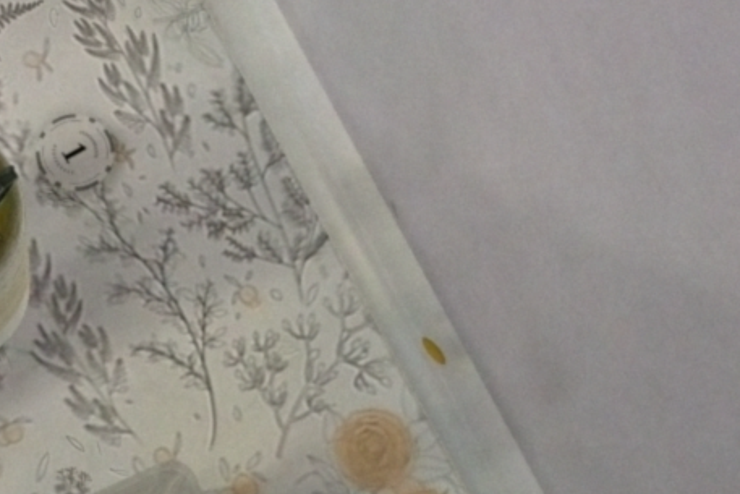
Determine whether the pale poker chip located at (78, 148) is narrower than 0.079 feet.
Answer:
Nope
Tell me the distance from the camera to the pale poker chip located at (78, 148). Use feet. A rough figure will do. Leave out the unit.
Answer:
4
